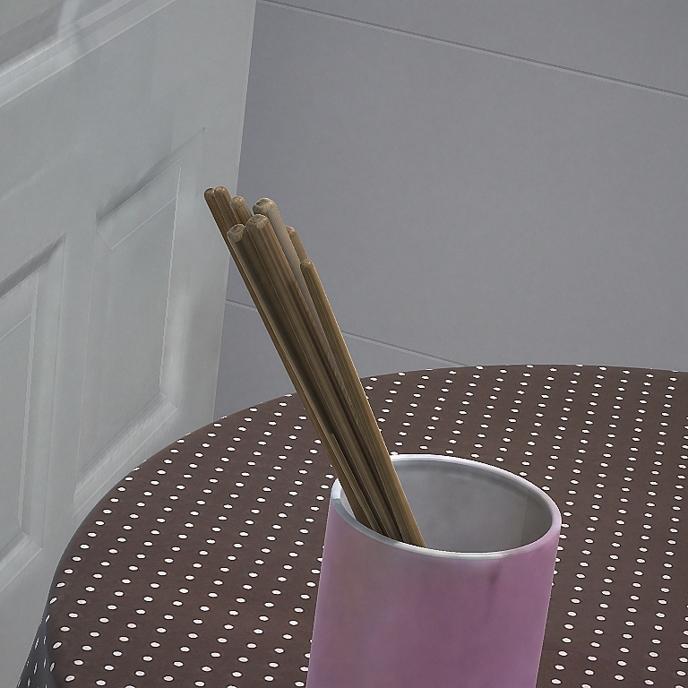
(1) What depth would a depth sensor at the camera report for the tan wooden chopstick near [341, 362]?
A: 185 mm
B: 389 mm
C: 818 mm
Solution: C: 818 mm
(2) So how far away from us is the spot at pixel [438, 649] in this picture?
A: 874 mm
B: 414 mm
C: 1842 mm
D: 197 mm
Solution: A: 874 mm
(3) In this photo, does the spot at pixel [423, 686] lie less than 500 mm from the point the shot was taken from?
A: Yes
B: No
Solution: B: No
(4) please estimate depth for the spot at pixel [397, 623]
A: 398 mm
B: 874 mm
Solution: B: 874 mm
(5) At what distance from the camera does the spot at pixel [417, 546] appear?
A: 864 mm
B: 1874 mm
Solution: A: 864 mm
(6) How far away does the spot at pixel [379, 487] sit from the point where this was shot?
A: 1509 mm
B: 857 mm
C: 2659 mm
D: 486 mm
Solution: B: 857 mm
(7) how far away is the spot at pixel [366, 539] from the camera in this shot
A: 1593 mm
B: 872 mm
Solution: B: 872 mm
